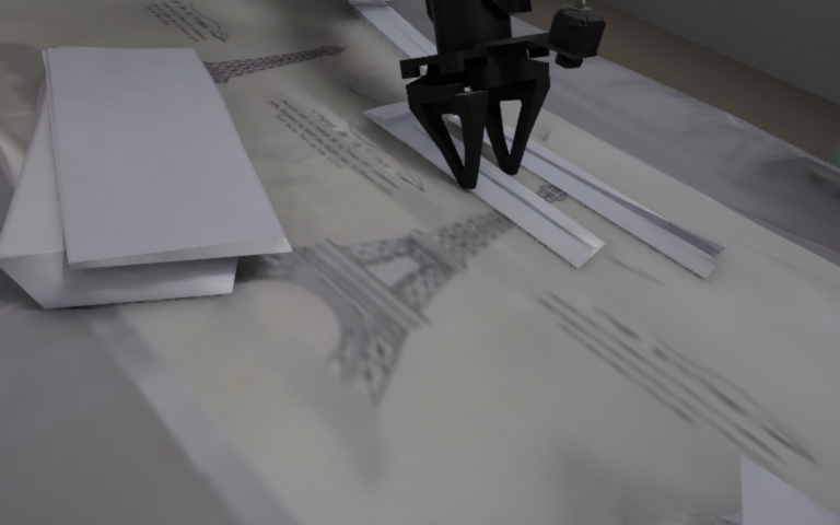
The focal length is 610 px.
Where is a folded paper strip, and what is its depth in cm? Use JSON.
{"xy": [549, 229], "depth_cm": 45.0}
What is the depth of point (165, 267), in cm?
32.5
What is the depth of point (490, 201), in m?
0.468
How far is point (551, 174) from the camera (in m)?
0.515
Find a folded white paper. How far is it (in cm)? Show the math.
Pixel: (118, 175)
Opposite edges: (55, 156), (238, 135)
Apparent span = sqrt((238 - 55)**2 + (156 - 135)**2) = 184 px
Real span ~ 10.8 cm
Depth = focal length * real span / apparent span = 610 * 10.8 / 184 = 35.8 cm
